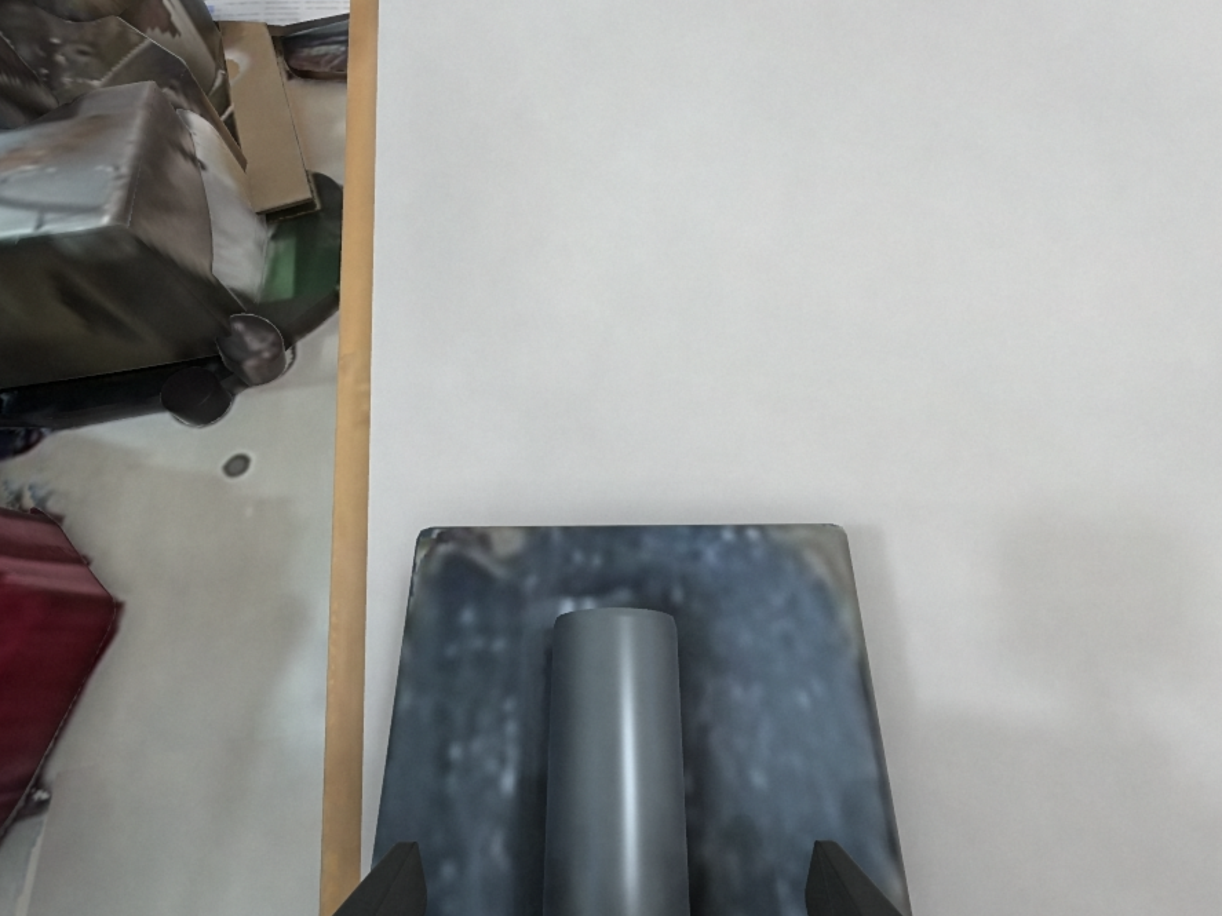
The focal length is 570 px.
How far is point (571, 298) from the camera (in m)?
0.21
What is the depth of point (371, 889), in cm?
7.5
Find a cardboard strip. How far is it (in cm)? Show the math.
Position in the image: (262, 143)
Edges: (237, 118), (289, 105)
Apparent size = sqrt((289 - 237)^2 + (118 - 105)^2) = 54 px
Physical size: about 3.4 cm
Distance from the camera = focal length * physical size / apparent size = 570 * 3.4 / 54 = 35.9 cm
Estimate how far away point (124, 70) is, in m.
0.29
